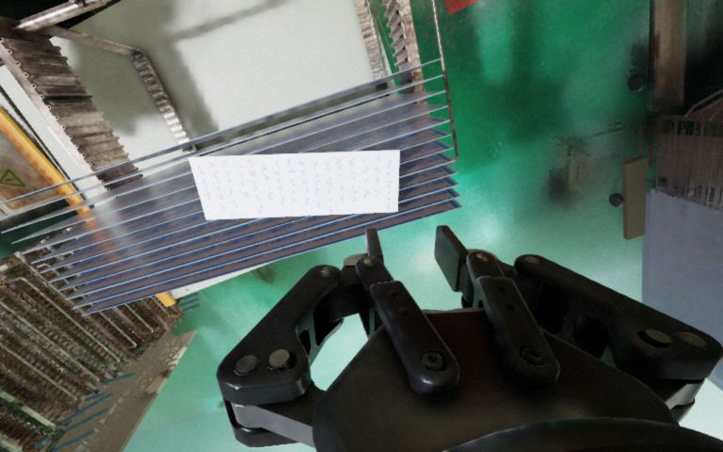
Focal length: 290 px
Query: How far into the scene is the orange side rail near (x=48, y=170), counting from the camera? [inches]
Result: 25.1 in
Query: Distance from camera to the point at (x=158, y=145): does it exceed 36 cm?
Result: Yes
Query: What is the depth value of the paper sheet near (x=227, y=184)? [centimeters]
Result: 30.1 cm
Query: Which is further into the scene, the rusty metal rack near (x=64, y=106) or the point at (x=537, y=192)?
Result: The point at (x=537, y=192)
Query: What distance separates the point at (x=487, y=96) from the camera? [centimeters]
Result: 138.3 cm
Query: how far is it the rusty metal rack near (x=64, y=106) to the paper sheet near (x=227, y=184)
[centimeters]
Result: 34.2 cm
